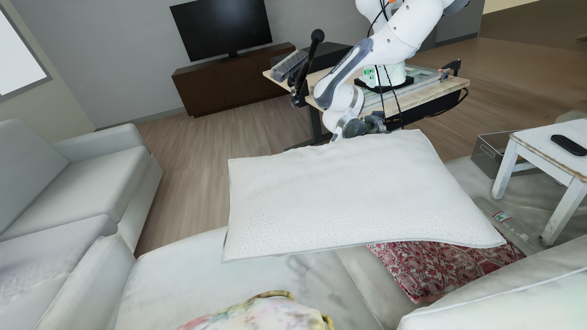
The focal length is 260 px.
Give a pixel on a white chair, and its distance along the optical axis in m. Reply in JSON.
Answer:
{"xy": [552, 164], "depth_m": 0.791}

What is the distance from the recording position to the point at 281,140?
2.628 metres

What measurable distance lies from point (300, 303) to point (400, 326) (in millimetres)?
517

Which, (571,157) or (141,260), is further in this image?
(141,260)

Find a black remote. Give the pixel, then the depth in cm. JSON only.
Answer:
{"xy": [571, 144], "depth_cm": 80.0}

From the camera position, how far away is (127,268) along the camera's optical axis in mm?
1064

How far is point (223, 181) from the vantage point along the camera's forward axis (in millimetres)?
2215

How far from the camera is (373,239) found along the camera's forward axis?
502mm

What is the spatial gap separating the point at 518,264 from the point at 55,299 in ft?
4.074

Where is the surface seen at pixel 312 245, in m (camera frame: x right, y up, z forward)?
(0.038, -0.156, 0.512)

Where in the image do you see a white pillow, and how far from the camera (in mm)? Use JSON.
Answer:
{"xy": [383, 207], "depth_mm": 515}

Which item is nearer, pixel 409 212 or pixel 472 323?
pixel 472 323

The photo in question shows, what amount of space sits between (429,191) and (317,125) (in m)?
1.707

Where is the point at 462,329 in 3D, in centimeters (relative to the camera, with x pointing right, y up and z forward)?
(24.5, -23.8, 38.1)

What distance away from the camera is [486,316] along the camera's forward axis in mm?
392

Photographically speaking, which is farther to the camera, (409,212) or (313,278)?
(313,278)

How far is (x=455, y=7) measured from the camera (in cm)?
69.8

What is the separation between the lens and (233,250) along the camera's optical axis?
0.531 metres

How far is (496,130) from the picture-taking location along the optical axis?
209.4 centimetres

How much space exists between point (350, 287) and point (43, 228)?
1666mm
